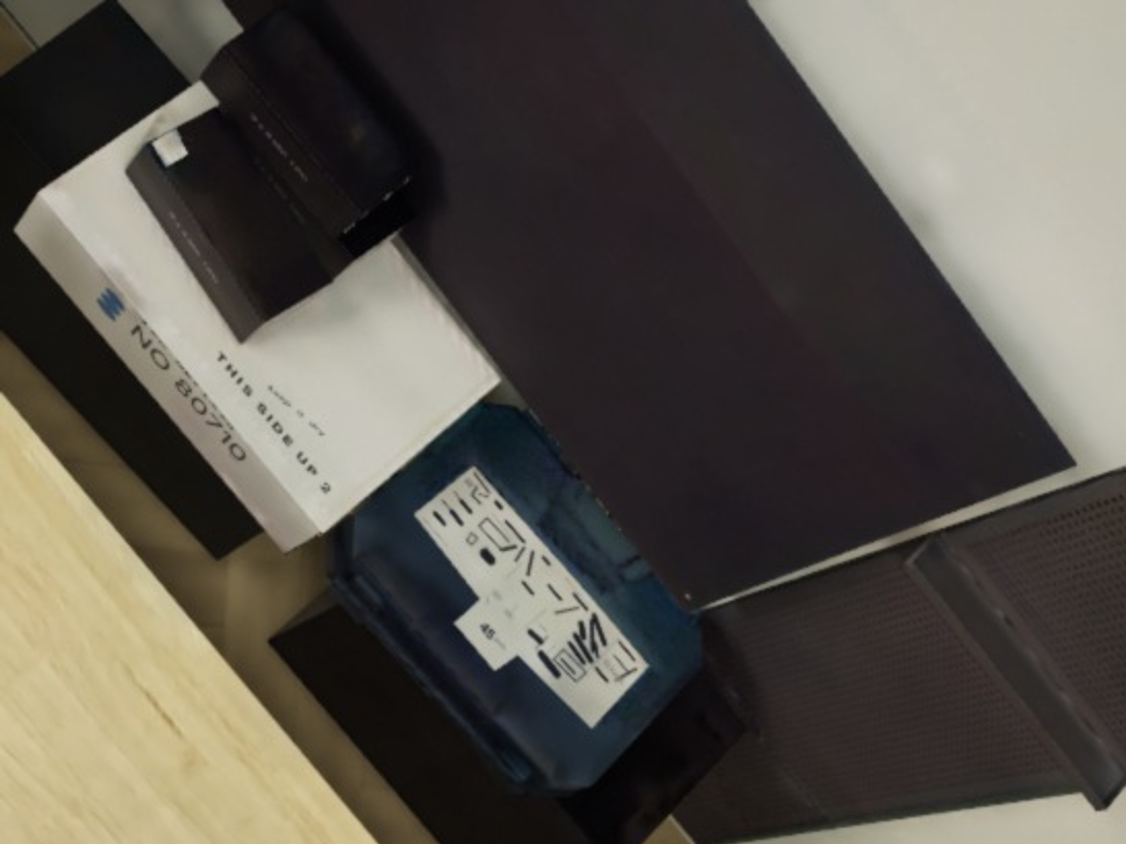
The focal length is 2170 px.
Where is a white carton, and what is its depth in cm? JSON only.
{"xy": [295, 434], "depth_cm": 214.3}
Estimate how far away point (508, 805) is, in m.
2.47
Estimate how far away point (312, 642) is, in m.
2.55
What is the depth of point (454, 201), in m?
2.15
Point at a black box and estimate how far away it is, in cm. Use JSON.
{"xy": [293, 83], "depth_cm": 205.6}
